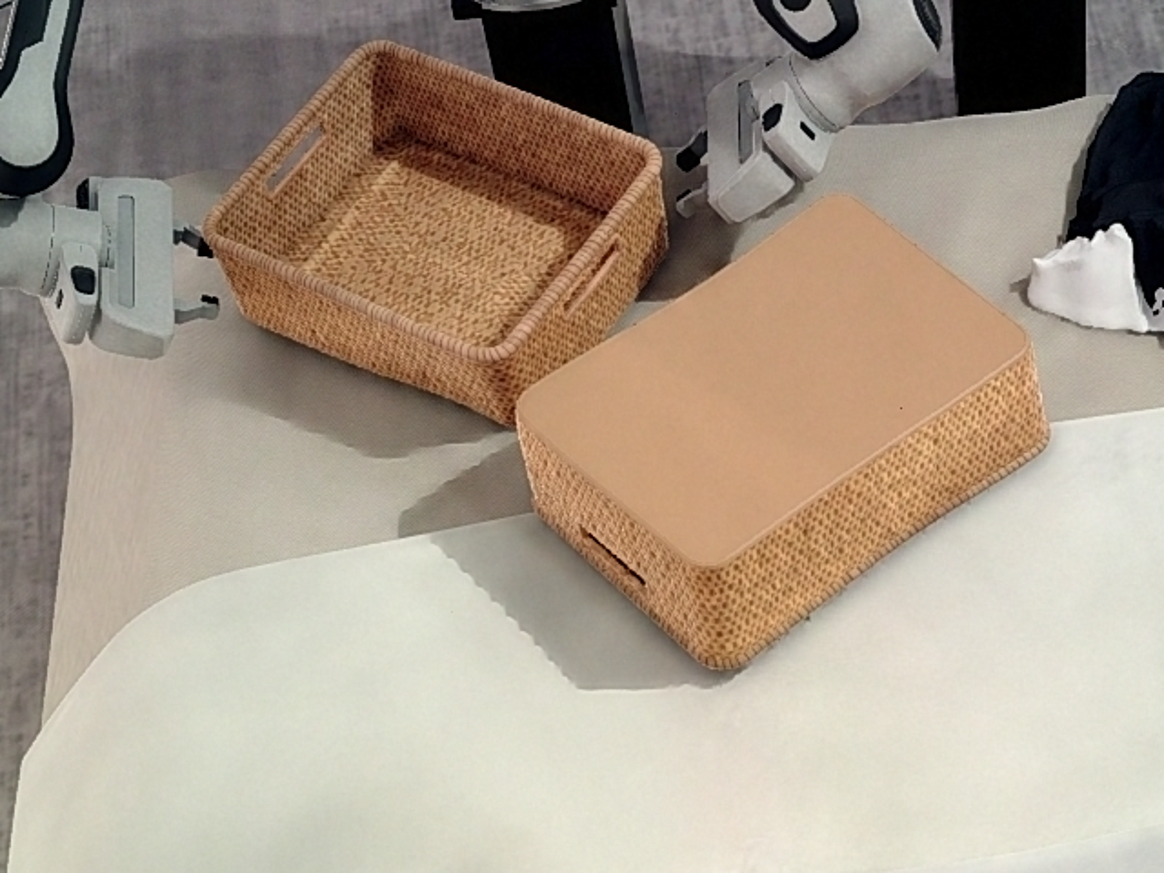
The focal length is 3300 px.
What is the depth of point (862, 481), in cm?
280.5
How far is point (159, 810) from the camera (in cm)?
287.4
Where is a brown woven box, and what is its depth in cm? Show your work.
Location: (746, 486)
Edges: (589, 560), (972, 287)
Size in the image = √((972 - 589)² + (560 - 287)²) = 470 px
True size ≈ 41.4 cm
Depth = focal length × true size / size in the image = 3300 × 41.4 / 470 = 290.7 cm
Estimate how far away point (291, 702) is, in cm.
290.1
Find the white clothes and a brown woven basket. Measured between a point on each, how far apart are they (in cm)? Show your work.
White clothes: at (1115, 297), depth ≈ 303.2 cm
Brown woven basket: at (391, 208), depth ≈ 325.4 cm
Offset across the image ≈ 68.4 cm
Depth offset = 325.4 - 303.2 = 22.2 cm
Distance = √(offset across the image² + depth offset²) = √(68.4² + 22.2²) = 71.9 cm
